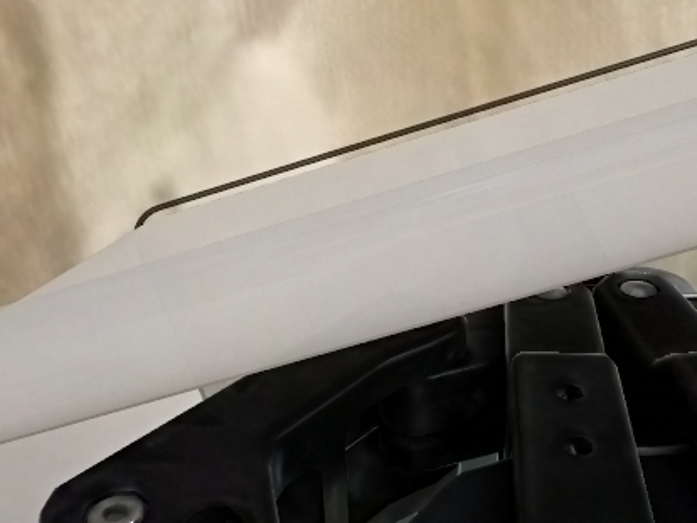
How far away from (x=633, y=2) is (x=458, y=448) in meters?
0.086

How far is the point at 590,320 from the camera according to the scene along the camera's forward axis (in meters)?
0.115

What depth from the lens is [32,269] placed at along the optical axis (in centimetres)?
18.0

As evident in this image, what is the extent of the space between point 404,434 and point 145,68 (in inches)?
3.28

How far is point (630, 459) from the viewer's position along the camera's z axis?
0.276 ft

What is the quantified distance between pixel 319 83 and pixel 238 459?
9.0cm

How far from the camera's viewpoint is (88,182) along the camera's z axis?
17.4cm

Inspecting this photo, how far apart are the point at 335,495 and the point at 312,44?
0.086 meters

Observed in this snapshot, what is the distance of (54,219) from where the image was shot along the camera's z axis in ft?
0.579

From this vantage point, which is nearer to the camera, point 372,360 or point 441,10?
point 372,360

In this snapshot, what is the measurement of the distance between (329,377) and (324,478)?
12 millimetres

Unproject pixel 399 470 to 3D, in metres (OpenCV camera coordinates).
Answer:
(0.007, 0.029, 0.125)

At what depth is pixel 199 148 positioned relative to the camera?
17.1 cm

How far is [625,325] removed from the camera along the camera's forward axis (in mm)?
115

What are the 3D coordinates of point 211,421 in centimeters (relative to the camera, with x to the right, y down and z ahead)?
(-1.5, 1.7, 9.9)

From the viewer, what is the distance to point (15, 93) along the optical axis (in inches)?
6.65

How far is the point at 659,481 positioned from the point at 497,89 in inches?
3.58

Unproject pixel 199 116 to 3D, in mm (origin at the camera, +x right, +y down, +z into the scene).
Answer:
(-27, -26, 169)

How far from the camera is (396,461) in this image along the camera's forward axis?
123mm
